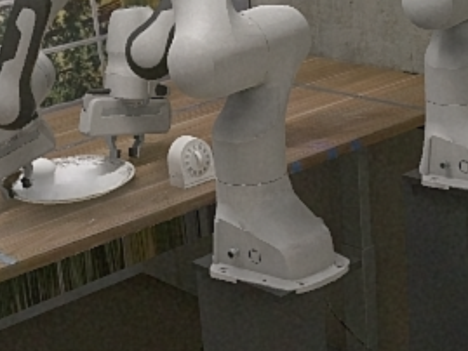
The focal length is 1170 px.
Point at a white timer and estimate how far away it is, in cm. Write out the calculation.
Position in the image: (192, 152)
Opposite edges: (187, 135), (194, 185)
Size in pixels = √((194 - 187)² + (185 - 135)²) = 50 px
True size ≈ 9.4 cm
Depth = focal length · true size / size in pixels = 1170 · 9.4 / 50 = 220.0 cm
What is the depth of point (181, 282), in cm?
384.2
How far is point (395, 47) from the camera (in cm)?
286.0
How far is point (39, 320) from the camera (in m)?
3.72
